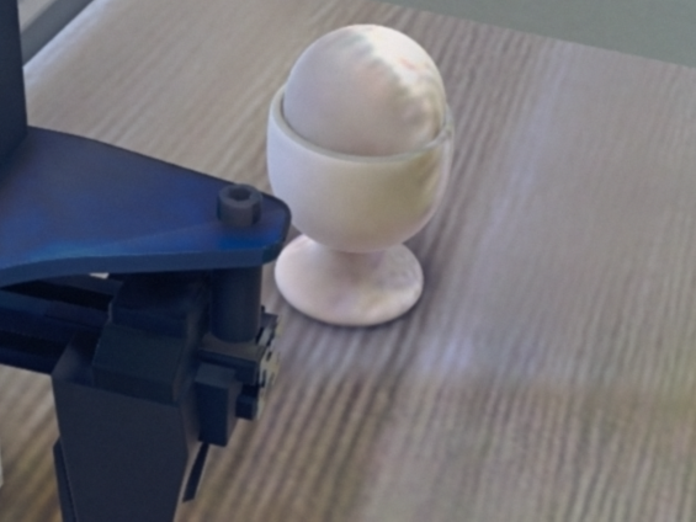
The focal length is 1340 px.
grip width for the egg at [387, 107]:
4.0 centimeters
